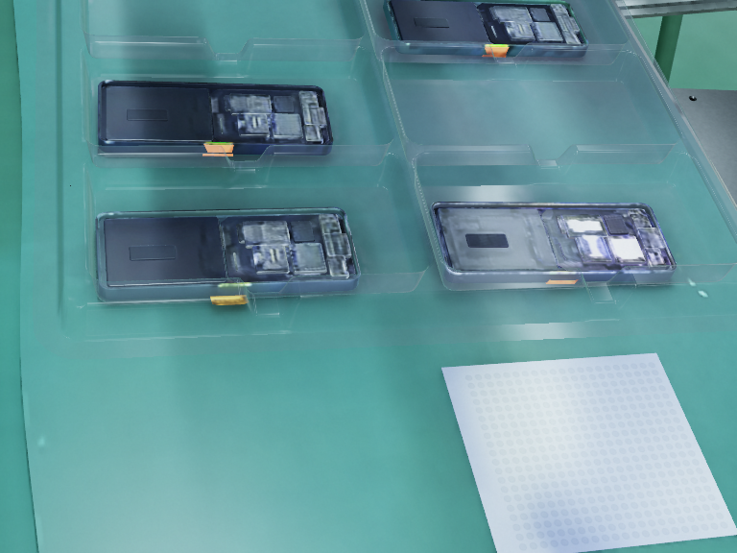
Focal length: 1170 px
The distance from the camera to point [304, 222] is 0.603 metres.
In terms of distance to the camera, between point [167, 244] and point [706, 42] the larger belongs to point [706, 42].
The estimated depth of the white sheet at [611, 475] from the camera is 0.534 metres.
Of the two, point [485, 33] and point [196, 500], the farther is point [485, 33].
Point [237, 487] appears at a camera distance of 0.502 metres.
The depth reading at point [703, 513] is 0.528 metres.
